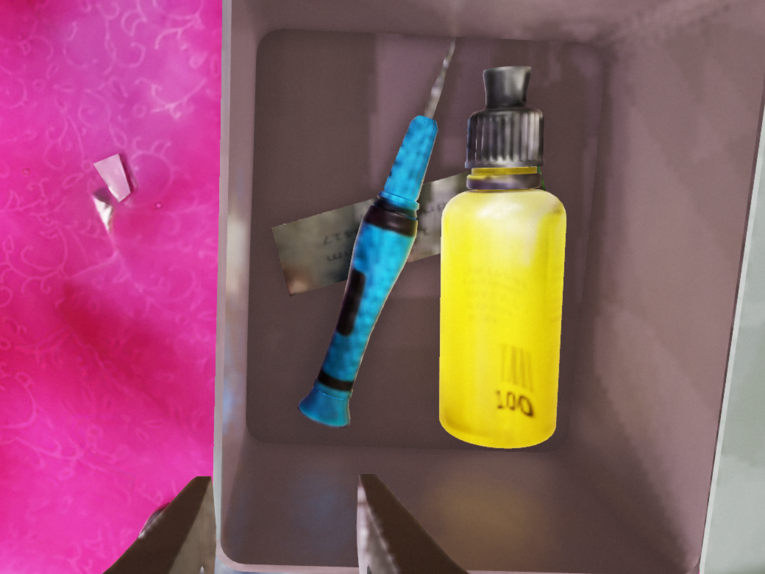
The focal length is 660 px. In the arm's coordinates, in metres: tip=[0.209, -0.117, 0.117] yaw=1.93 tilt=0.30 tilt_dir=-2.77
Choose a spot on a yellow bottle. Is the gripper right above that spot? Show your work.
Yellow bottle: at (521, 262)
Where the gripper would land: (289, 358)
Offset right in the picture ≈ 0.062 m
Offset up in the picture ≈ 0.034 m
Picture right, in the arm's axes = (cos(yaw), sin(yaw)) = (cos(1.93), sin(1.93)) = (-0.352, 0.936)
Picture up, in the arm's axes = (-sin(yaw), cos(yaw)) = (-0.936, -0.352)
Move = offset right · picture right + offset up · picture up = 0.062 · (-0.352, 0.936) + 0.034 · (-0.936, -0.352) = (-0.054, 0.046) m
New position = tip + move = (0.209, -0.117) + (-0.054, 0.046) = (0.155, -0.071) m
Length of the move = √((-0.054)² + 0.046²) = 0.071 m
Lined up (within 0.02 m)? 0.071 ≥ 0.02, so no
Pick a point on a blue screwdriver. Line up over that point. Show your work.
Blue screwdriver: at (396, 239)
Where the gripper would land: (289, 358)
Offset right in the picture ≈ 0.031 m
Offset up in the picture ≈ 0.041 m
Picture right, in the arm's axes = (cos(yaw), sin(yaw)) = (cos(1.93), sin(1.93)) = (-0.352, 0.936)
Picture up, in the arm's axes = (-sin(yaw), cos(yaw)) = (-0.936, -0.352)
Move = offset right · picture right + offset up · picture up = 0.031 · (-0.352, 0.936) + 0.041 · (-0.936, -0.352) = (-0.049, 0.015) m
New position = tip + move = (0.209, -0.117) + (-0.049, 0.015) = (0.160, -0.102) m
Length of the move = √((-0.049)² + 0.015²) = 0.051 m
Lined up already (within 0.02 m)? 0.051 ≥ 0.02, so no
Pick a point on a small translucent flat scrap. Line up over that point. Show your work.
Small translucent flat scrap: at (109, 165)
Where the gripper would land: (289, 358)
Offset right in the picture ≈ -0.057 m
Offset up in the picture ≈ 0.063 m
Picture right, in the arm's axes = (cos(yaw), sin(yaw)) = (cos(1.93), sin(1.93)) = (-0.352, 0.936)
Picture up, in the arm's axes = (-sin(yaw), cos(yaw)) = (-0.936, -0.352)
Move = offset right · picture right + offset up · picture up = -0.057 · (-0.352, 0.936) + 0.063 · (-0.936, -0.352) = (-0.039, -0.076) m
New position = tip + move = (0.209, -0.117) + (-0.039, -0.076) = (0.170, -0.193) m
Length of the move = √((-0.039)² + (-0.076)²) = 0.085 m
Lined up already (within 0.02 m)? 0.085 ≥ 0.02, so no
